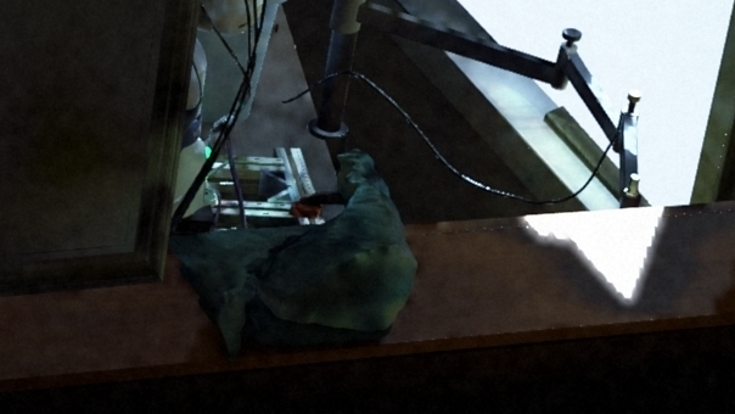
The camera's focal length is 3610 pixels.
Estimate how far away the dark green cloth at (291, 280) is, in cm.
379.5
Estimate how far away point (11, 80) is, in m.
3.39
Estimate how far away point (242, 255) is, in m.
3.82
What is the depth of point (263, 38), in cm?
501.8
